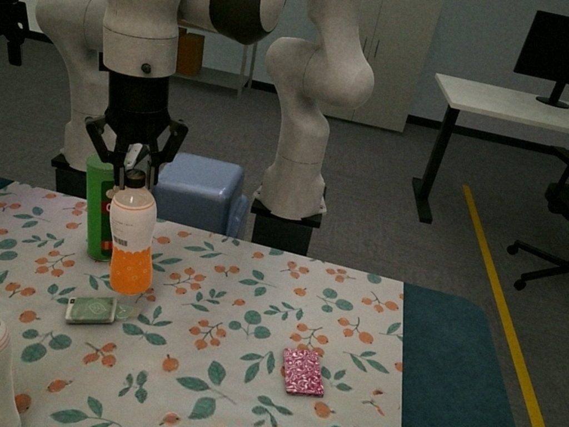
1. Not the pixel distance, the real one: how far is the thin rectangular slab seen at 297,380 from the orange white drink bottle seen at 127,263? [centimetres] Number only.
31.3
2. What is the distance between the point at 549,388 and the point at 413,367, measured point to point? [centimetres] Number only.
143.4
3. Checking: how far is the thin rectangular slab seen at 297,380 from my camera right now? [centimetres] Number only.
76.3
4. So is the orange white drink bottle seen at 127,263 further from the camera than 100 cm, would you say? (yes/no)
no
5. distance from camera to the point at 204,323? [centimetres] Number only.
84.4
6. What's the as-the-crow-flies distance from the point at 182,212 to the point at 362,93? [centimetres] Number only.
54.9
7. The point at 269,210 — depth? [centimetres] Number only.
119.0
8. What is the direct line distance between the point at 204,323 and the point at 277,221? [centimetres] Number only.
40.1
